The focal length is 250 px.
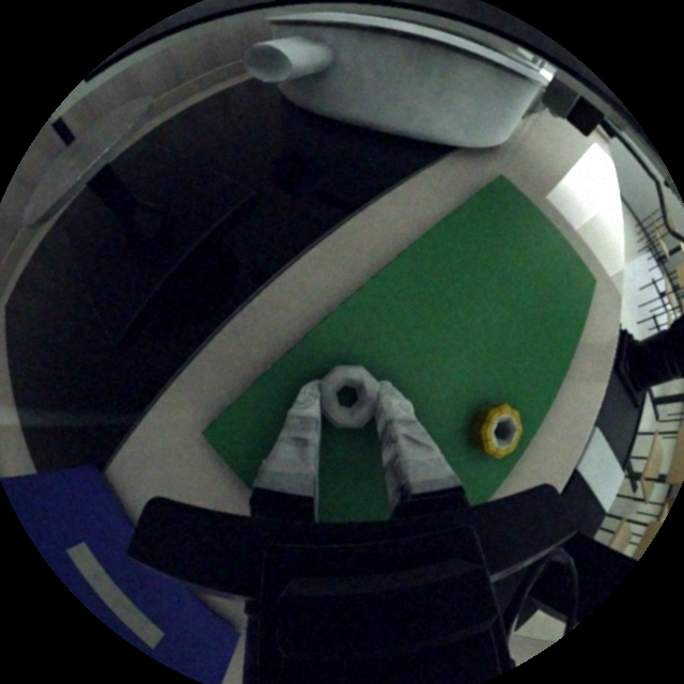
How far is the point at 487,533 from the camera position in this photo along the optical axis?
0.123 ft

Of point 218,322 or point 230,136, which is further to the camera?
point 230,136

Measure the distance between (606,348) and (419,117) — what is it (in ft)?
0.93

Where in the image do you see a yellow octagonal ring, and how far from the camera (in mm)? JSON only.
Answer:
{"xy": [507, 432], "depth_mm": 114}

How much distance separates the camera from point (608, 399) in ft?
0.70

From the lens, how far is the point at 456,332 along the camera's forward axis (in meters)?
0.14

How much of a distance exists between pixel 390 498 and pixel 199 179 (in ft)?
0.79

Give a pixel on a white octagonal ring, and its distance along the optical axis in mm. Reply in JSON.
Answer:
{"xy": [347, 417], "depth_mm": 108}

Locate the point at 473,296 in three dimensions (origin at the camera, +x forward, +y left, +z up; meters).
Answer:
(0.144, -0.083, 0.029)

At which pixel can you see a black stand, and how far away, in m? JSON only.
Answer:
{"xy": [146, 228], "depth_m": 0.133}

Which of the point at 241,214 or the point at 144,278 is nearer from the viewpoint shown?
the point at 144,278

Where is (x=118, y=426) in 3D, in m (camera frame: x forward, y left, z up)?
(0.117, 0.151, -0.057)

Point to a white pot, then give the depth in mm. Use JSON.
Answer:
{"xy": [302, 62], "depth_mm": 103}

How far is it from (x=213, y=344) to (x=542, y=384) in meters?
0.21

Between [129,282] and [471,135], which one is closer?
[129,282]

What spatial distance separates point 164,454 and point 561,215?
42.9 cm

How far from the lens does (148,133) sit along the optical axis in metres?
0.19

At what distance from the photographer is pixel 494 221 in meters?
0.16

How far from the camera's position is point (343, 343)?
13.3cm

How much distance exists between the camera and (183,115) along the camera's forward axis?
19.6 centimetres

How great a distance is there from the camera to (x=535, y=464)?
0.13 metres
